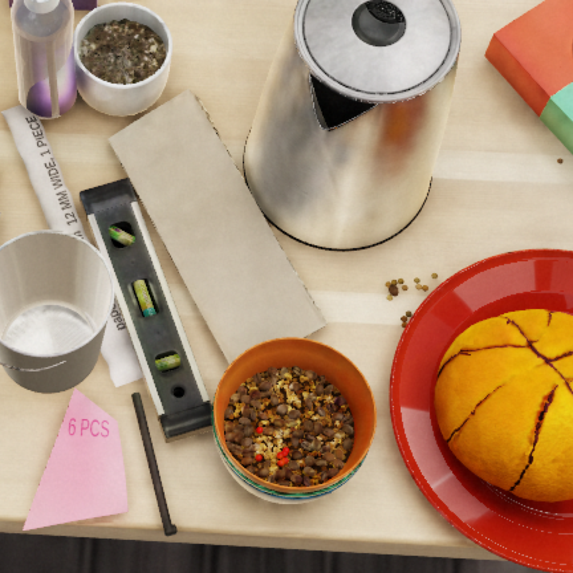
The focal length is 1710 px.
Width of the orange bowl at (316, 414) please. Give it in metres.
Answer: around 0.12 m
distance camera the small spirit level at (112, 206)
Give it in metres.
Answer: around 1.38 m
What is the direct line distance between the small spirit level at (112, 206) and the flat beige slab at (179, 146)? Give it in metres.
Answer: around 0.08 m
